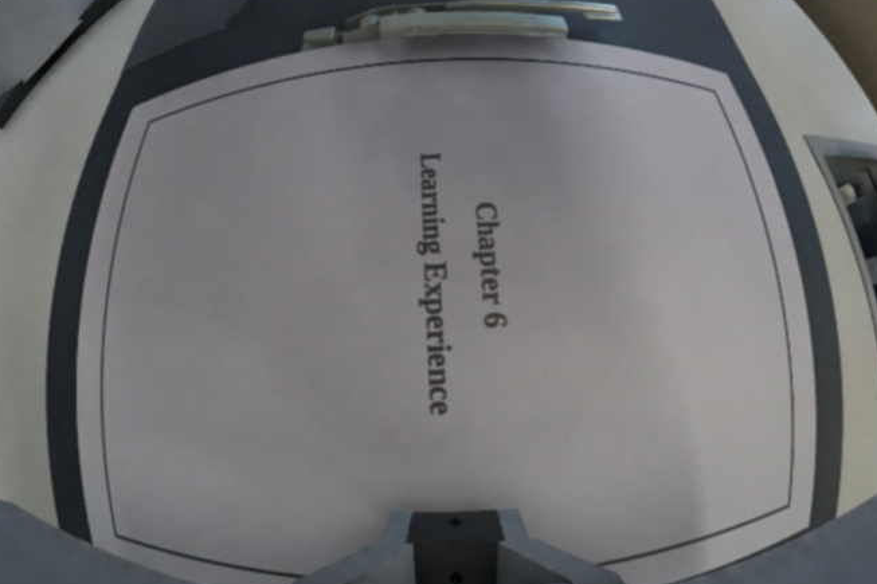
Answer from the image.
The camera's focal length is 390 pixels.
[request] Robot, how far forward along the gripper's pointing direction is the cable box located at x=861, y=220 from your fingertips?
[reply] 8.8 cm.
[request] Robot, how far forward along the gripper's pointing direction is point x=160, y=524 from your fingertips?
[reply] 1.3 cm.
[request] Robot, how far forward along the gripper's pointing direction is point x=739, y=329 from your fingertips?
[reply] 2.4 cm.
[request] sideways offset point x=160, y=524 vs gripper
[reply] Left 10.3 cm.
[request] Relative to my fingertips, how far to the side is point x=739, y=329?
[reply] Right 9.9 cm.
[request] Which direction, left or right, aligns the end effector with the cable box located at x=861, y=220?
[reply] Right.
